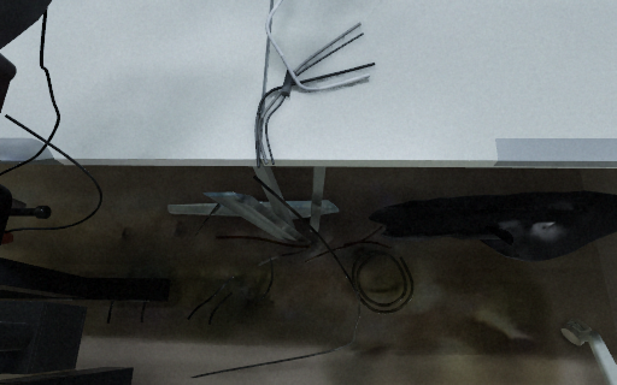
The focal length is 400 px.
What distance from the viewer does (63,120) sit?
63.9 centimetres

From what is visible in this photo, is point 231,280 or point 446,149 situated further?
point 231,280

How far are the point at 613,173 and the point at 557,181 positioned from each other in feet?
0.593

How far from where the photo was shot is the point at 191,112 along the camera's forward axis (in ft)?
2.060

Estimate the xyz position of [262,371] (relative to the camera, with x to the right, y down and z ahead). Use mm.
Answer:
(-134, 517, 1159)

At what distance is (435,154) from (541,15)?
1.016ft

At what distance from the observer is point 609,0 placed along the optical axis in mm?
646

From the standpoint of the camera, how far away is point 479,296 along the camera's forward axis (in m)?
1.188

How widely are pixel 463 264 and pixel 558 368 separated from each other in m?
0.366

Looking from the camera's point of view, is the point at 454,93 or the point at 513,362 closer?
the point at 454,93

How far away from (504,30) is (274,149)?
1.362ft

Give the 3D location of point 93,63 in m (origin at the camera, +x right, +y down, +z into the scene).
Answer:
(-0.362, -0.218, 0.674)

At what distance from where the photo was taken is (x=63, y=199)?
139.0 cm

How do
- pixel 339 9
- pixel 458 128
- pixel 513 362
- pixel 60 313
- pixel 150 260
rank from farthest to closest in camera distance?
pixel 150 260, pixel 513 362, pixel 339 9, pixel 458 128, pixel 60 313

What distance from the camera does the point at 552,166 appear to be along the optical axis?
578mm

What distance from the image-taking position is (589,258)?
120.4 cm

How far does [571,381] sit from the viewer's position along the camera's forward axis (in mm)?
1096

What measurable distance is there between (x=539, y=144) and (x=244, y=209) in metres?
0.720

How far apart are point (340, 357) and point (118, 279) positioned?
70.1 cm

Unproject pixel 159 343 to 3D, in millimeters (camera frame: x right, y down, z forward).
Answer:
(-447, 454, 1204)

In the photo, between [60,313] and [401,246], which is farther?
[401,246]

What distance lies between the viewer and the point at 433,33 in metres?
0.648

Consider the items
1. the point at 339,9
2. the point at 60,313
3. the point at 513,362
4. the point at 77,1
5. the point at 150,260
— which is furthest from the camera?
the point at 150,260
